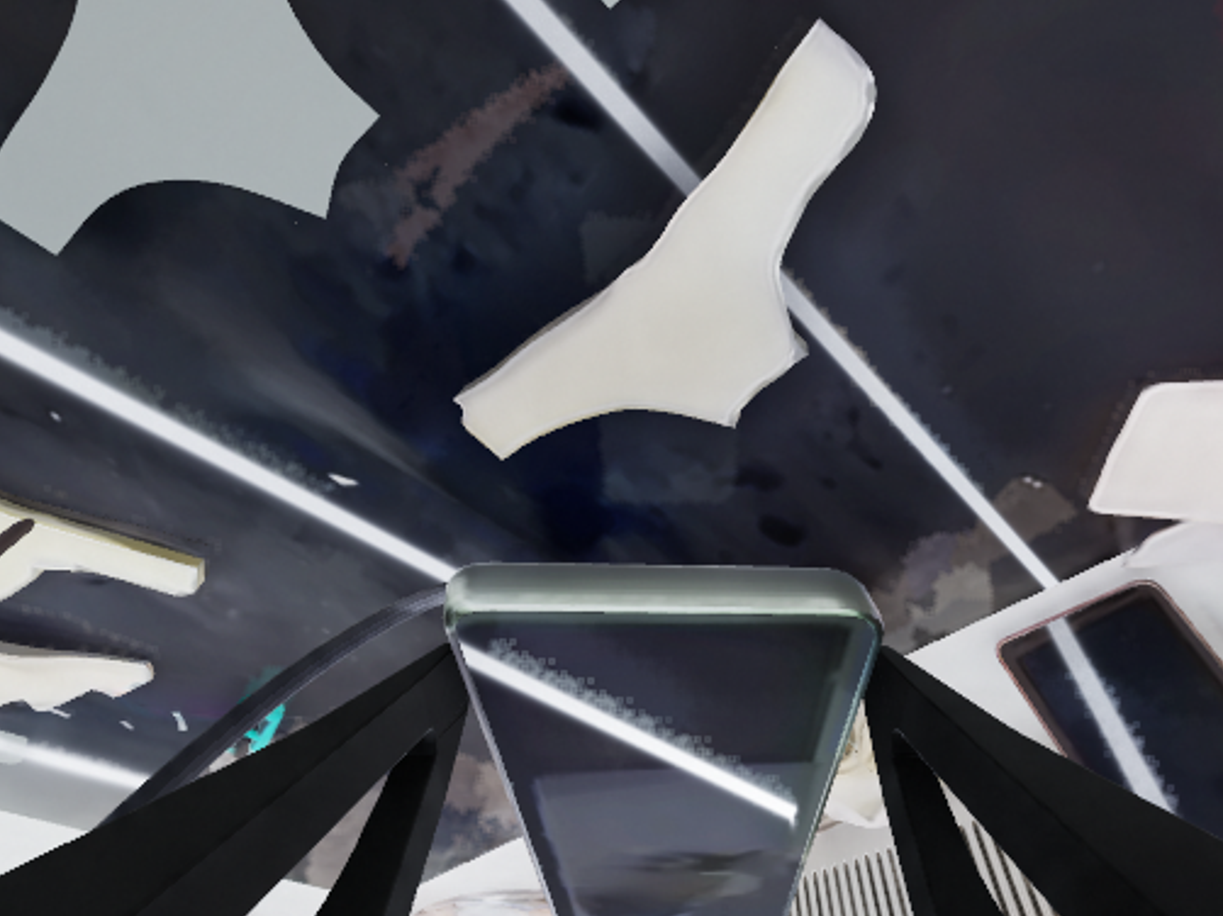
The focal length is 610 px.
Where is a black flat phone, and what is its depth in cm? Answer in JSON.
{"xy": [605, 693], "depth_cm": 11.3}
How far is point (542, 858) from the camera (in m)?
0.161
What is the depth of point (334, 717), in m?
0.079
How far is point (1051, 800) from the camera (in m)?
0.062
